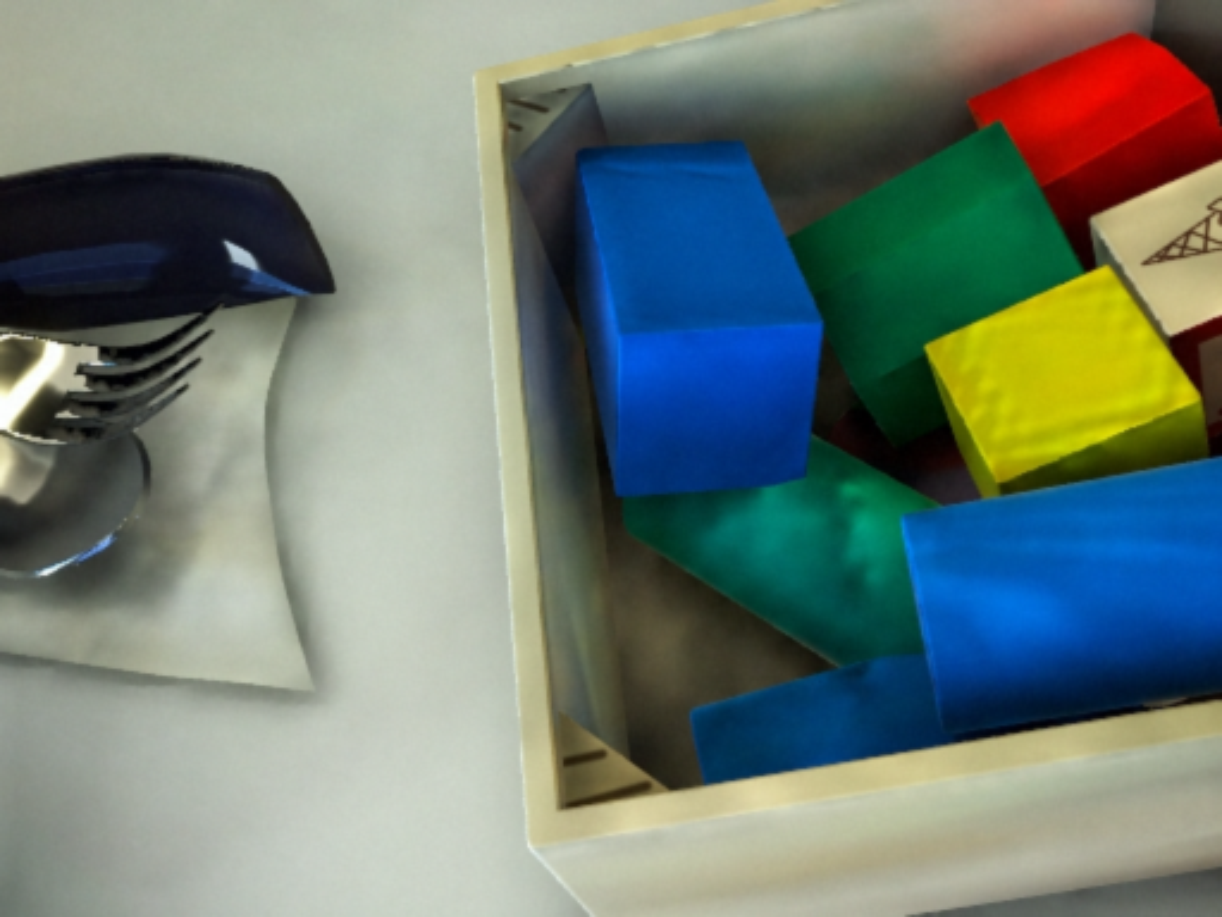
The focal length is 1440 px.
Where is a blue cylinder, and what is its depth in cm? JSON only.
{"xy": [1087, 617], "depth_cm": 17.3}
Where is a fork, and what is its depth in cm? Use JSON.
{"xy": [25, 368], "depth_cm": 28.6}
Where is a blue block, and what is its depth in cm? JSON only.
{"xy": [683, 302], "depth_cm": 20.4}
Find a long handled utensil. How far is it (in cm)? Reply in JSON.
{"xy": [184, 230], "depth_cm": 29.6}
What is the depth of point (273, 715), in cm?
25.3
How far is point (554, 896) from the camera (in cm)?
22.6
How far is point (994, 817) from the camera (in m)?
0.18
